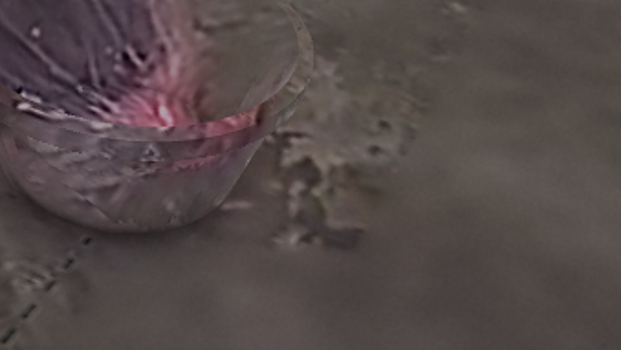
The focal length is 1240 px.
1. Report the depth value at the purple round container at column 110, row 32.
67.7 cm
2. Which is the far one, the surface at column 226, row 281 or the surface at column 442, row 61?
The surface at column 442, row 61
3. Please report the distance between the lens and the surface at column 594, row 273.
64.7 cm
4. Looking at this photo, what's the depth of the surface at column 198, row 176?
58.0 cm
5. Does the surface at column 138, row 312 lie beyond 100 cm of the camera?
No
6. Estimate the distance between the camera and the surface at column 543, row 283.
63.5 cm
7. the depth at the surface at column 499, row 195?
68.4 cm
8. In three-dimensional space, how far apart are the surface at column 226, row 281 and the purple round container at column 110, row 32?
16.9 cm
